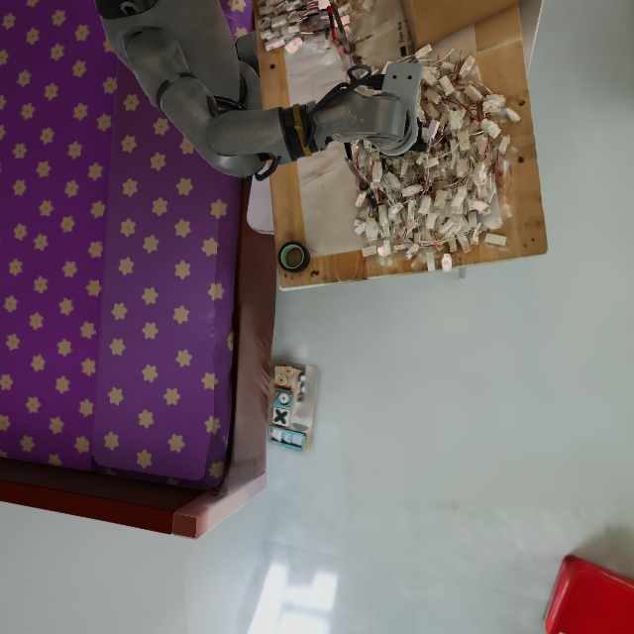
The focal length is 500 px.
1. From the camera, how far is the black tape roll seen at (296, 269), in meters? A rough figure will do. Leave out the unit.
0.9
2. From the camera, how far is pixel (185, 265), in meters? A rough figure will do. Leave out the unit.
1.3
3. From the camera, how far is pixel (106, 169), in meters? A rough figure will do. Leave out the unit.
1.4
4. From the camera, how far is pixel (164, 379), in meters? A rough figure will do. Leave out the unit.
1.3
